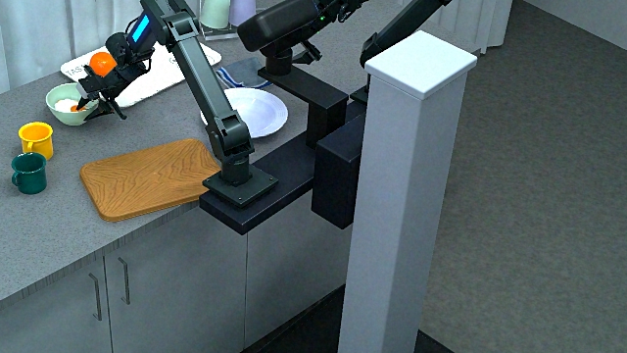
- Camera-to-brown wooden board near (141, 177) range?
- approximately 7.7 ft
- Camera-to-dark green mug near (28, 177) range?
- approximately 7.4 ft
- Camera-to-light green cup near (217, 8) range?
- approximately 9.3 ft
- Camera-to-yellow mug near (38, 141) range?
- approximately 7.7 ft
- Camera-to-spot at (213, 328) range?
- approximately 8.9 ft
